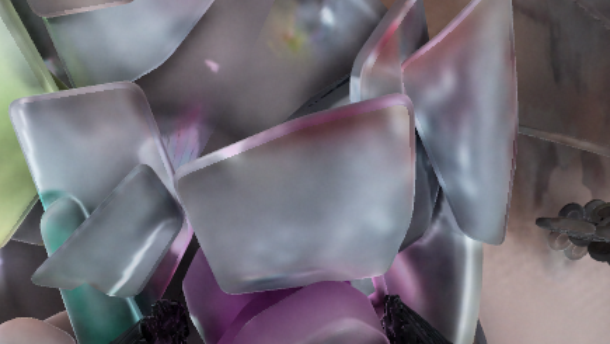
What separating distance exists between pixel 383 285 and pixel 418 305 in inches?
0.46

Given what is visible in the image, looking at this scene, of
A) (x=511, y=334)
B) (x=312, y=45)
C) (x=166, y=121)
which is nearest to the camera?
(x=312, y=45)

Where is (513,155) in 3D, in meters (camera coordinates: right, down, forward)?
(0.046, -0.004, 0.080)

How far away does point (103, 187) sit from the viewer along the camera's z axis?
0.258 ft

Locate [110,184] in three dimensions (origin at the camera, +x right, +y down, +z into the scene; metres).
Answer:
(-0.041, 0.003, 0.079)

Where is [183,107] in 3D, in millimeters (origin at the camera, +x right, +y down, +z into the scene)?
(-41, -22, 124)

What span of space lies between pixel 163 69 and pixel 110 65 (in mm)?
28

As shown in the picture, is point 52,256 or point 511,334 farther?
point 511,334

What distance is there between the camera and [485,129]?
0.077 metres

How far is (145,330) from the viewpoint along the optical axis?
0.074m

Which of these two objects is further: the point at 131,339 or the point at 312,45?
the point at 312,45

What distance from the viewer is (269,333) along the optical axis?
0.075m

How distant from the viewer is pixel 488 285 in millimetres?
158

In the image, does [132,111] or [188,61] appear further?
[188,61]

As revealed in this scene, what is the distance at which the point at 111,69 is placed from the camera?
89mm

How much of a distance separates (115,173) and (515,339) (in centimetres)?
17.0

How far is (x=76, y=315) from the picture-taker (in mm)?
84

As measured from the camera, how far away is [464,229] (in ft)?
0.288

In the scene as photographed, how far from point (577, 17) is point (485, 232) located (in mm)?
150

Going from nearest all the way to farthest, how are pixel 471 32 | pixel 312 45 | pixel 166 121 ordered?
1. pixel 471 32
2. pixel 312 45
3. pixel 166 121

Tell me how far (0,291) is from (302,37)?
0.115 meters

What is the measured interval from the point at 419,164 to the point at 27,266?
117 mm

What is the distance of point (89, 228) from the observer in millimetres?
76
